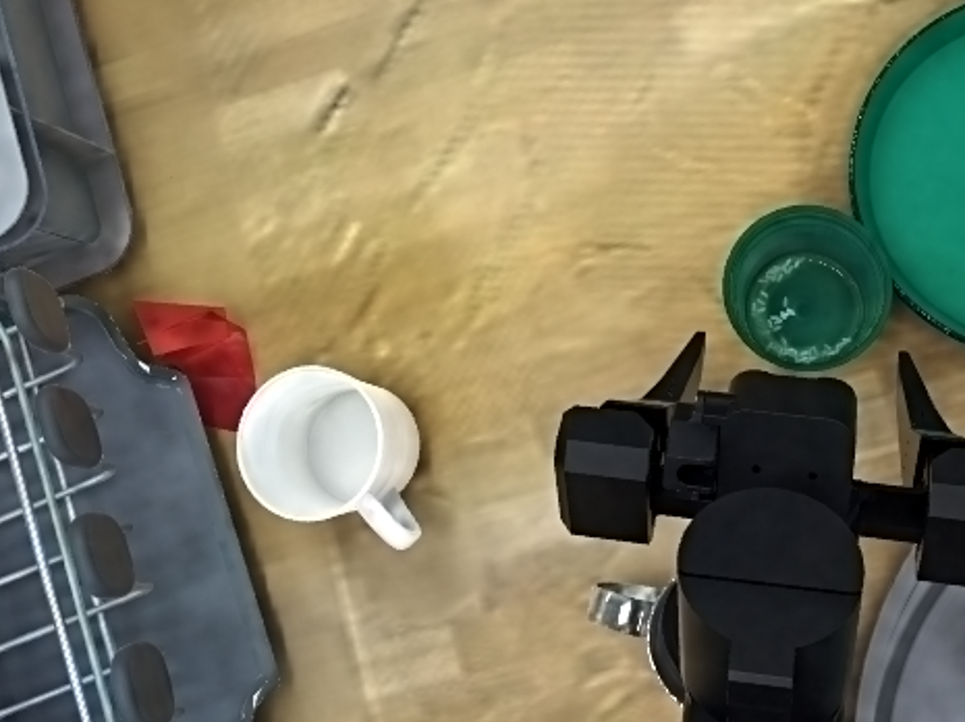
To grasp the white cup at (289, 436), the gripper must open about 2.7 inches.
The green cup at (781, 272) has a width of 3.0 inches.
The distance from the camera to the green cup at (781, 272) comes out to 27.5 inches.
